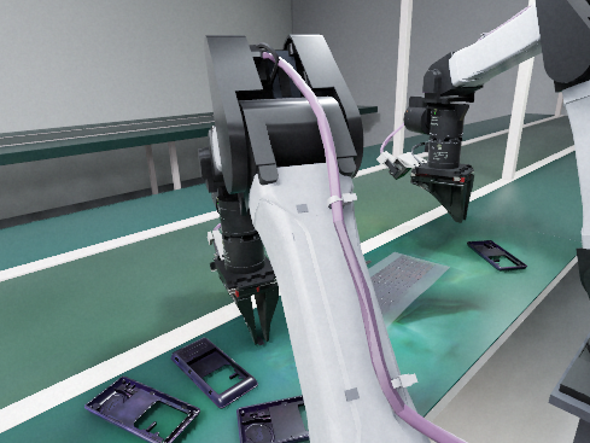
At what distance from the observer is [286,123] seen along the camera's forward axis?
0.259 metres

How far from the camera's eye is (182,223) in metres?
1.039

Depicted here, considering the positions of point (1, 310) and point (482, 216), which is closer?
point (1, 310)

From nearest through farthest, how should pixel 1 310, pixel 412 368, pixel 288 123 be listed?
pixel 288 123, pixel 412 368, pixel 1 310

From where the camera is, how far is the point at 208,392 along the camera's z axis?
18.83 inches

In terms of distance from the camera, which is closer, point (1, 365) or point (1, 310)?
point (1, 365)

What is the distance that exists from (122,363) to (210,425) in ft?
0.568

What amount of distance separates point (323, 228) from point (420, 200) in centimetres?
100.7

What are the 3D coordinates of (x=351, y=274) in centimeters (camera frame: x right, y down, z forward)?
(3.1, 2.9, 22.3)

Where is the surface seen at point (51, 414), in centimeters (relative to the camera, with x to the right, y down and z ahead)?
(-27.9, 22.1, 46.3)

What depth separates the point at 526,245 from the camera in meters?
0.858

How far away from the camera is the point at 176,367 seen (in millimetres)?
531

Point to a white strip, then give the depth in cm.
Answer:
(50,394), 49.3 cm

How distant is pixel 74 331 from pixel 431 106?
0.710m

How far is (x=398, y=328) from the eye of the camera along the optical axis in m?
0.596

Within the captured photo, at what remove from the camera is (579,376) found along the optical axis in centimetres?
46.7

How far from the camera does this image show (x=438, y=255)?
82.6 cm

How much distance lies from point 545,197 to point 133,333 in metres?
1.142

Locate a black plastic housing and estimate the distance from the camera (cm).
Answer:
(186, 359), 52.9 cm
